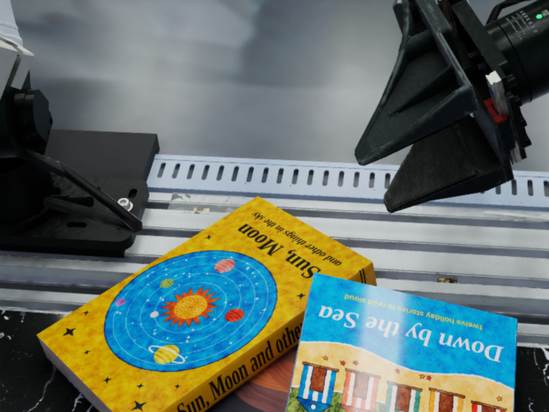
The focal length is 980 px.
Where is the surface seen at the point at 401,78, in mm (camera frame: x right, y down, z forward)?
(79, -79, 608)

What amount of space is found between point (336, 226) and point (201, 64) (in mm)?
253

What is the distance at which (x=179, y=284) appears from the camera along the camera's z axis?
69.0cm

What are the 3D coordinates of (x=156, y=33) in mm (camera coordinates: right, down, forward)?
(-117, -171, 973)

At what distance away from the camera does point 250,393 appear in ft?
2.057

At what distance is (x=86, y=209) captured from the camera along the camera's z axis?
715 millimetres

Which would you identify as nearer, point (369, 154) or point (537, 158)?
point (369, 154)

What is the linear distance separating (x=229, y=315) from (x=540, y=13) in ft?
0.909

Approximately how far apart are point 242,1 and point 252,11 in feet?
0.073

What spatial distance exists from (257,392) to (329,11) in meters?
0.478

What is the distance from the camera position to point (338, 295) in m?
0.602

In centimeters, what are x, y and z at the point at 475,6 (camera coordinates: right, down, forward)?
(19.9, -19.7, 97.2)

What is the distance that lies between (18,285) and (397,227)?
301 millimetres

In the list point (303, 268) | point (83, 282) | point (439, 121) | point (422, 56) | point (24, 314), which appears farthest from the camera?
point (83, 282)

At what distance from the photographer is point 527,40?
1.983 ft

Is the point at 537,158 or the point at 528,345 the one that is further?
the point at 537,158

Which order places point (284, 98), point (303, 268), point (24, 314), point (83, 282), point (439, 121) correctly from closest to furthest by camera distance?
1. point (439, 121)
2. point (303, 268)
3. point (24, 314)
4. point (83, 282)
5. point (284, 98)

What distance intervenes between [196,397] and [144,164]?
257mm

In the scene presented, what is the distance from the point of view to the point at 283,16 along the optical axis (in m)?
0.980

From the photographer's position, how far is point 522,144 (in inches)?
24.24

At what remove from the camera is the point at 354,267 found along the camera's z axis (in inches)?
26.25

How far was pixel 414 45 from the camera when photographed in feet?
1.988

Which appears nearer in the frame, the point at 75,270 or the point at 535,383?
the point at 535,383
